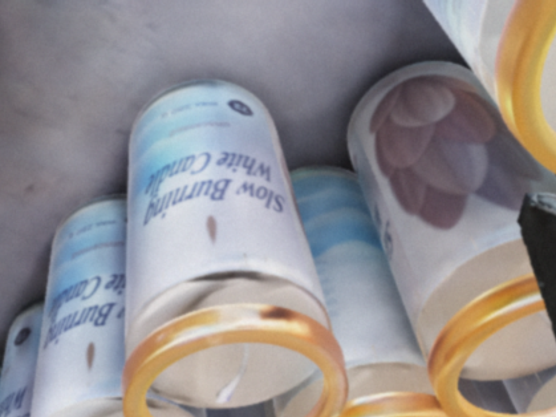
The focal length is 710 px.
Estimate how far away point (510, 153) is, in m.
0.24
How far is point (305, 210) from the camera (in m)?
0.31
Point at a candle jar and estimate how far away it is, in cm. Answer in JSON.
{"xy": [246, 286], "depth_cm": 20.5}
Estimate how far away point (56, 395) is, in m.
0.25
